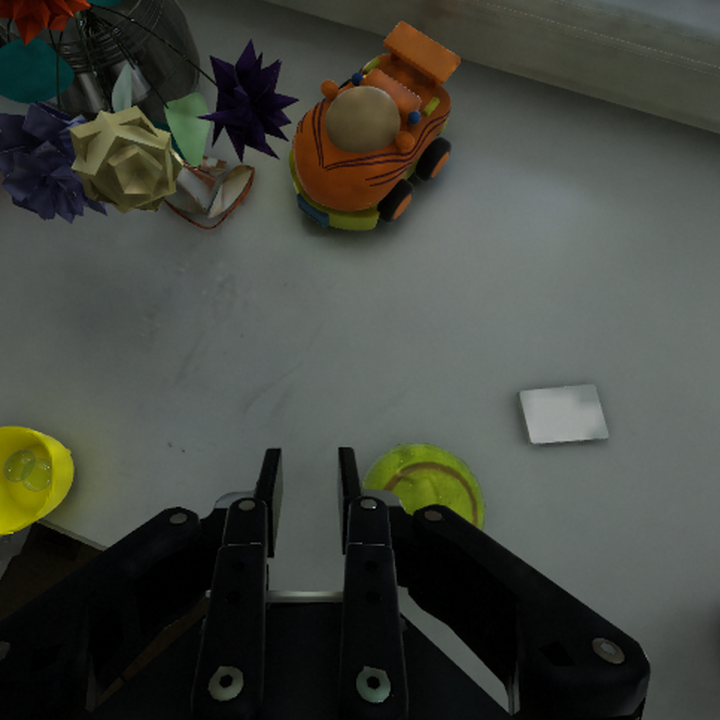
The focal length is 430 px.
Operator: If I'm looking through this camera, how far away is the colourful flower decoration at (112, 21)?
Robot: Maybe 11.7 in.
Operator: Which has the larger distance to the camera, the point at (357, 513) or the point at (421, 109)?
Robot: Probably the point at (421, 109).
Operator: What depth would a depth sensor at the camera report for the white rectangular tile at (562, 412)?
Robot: It's 11.3 in away.
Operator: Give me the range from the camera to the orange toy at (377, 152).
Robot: That's 10.0 in.
